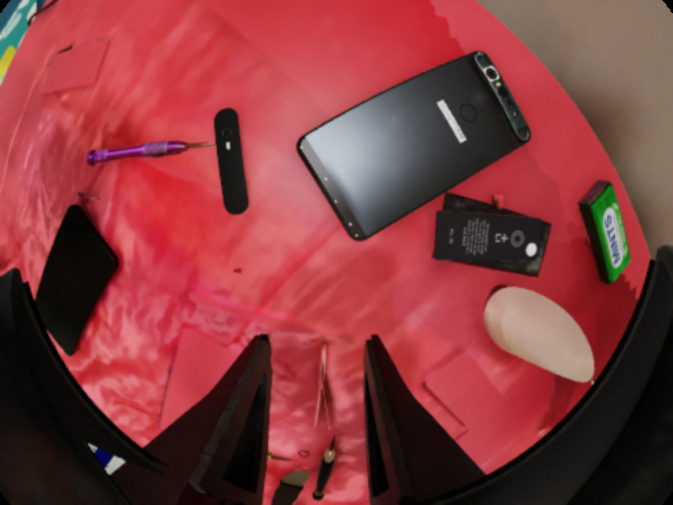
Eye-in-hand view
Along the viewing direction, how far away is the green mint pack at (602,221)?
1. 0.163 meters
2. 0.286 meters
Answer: 1
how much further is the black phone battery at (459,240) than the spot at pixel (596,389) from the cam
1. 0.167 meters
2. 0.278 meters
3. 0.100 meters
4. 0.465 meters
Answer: 1
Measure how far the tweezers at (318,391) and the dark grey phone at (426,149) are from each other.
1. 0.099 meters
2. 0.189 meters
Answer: 2
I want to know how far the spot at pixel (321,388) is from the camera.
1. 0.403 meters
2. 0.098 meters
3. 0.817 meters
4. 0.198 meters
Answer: 4
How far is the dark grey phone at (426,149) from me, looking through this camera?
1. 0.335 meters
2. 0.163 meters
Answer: 2
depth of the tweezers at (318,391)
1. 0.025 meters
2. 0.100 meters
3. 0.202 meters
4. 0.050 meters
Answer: 3
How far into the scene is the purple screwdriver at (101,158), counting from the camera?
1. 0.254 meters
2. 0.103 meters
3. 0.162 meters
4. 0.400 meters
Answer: 3
